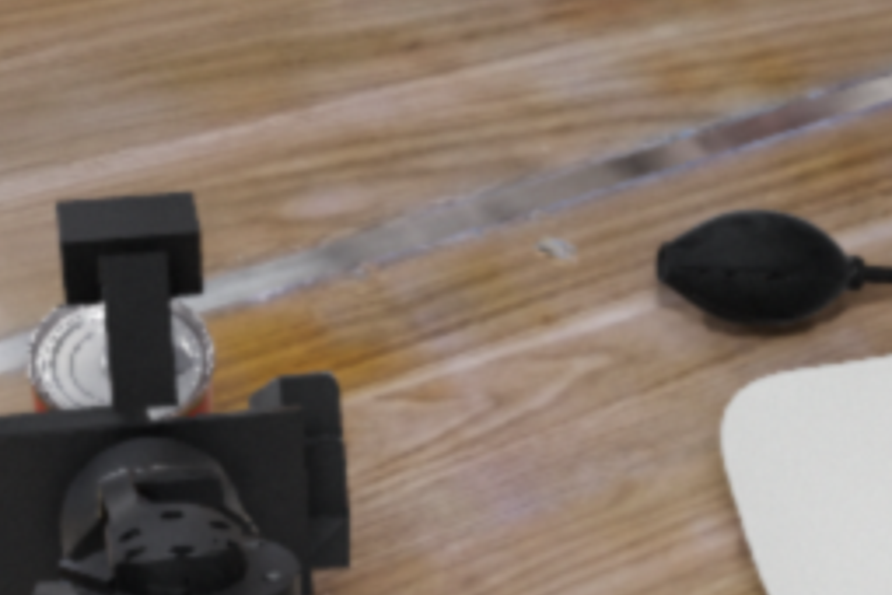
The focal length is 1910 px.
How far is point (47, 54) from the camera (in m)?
0.947
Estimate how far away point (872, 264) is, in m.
0.911
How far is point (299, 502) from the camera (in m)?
0.624
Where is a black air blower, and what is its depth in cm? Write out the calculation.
Position in the image: (743, 285)
Opposite edges: (806, 221), (806, 318)
Size in pixels = 318 − 221 = 97 px
Real size ≈ 4.3 cm
Distance from the camera = focal length × real size / size in pixels = 1910 × 4.3 / 97 = 84.7 cm
